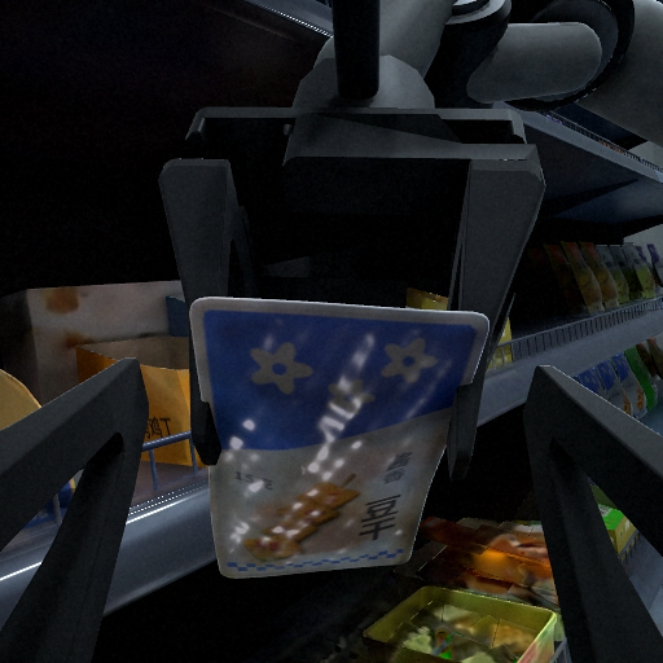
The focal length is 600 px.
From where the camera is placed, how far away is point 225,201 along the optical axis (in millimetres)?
160

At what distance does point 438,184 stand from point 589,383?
1727mm

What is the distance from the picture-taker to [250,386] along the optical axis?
139 mm

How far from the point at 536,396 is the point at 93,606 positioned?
0.284 ft

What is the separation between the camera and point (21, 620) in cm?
9.3

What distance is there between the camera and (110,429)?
0.102 meters

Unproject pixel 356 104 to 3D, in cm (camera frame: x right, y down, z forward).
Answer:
(0.8, -7.2, 19.0)

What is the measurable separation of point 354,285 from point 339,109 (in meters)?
0.056

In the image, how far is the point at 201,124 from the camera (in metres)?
0.179

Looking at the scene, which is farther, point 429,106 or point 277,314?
point 429,106

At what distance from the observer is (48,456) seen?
0.269 ft

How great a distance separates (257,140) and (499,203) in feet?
0.259

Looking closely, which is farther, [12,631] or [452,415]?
[452,415]

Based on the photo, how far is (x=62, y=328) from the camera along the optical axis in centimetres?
54.6

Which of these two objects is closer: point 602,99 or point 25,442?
point 25,442

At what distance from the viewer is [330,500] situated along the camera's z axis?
170 mm

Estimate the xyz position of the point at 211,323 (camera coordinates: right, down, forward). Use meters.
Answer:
(-0.026, -0.002, 0.127)
